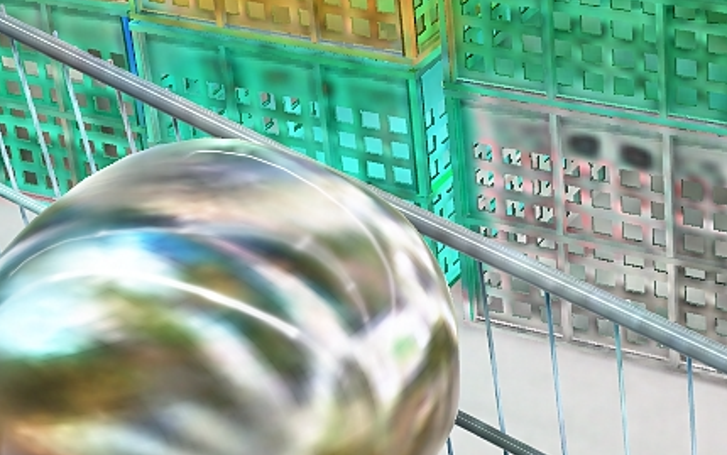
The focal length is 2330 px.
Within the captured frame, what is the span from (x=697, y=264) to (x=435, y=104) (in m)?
0.292

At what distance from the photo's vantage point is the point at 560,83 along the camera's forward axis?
74.37 inches

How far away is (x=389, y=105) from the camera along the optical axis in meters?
2.021

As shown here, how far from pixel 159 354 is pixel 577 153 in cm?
135.5

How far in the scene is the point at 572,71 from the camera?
1926mm

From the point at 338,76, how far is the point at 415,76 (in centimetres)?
8.5

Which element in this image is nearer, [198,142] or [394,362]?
[394,362]

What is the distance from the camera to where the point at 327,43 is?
201.8 cm

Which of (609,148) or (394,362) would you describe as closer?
(394,362)

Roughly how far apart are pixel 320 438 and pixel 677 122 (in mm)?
1299

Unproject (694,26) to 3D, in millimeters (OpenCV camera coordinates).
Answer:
(255, -155, 1794)

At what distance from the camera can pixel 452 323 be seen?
23.81 inches

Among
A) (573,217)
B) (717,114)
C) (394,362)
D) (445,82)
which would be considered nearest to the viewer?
(394,362)

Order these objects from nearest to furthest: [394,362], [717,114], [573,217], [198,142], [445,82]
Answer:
[394,362] < [198,142] < [717,114] < [445,82] < [573,217]

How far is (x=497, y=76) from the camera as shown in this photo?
1915 mm

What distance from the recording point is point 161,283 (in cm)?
57.8

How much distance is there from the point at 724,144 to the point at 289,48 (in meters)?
0.423

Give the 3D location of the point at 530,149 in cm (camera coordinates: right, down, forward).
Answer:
(13.8, -6.4, 193.0)

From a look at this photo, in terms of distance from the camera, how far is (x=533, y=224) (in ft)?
6.444

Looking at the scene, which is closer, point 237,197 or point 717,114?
point 237,197

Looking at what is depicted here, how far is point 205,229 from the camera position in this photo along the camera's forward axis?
1.932 feet

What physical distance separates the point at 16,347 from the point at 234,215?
6.4cm

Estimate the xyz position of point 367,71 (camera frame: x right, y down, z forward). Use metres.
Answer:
(0.004, -0.134, 2.006)
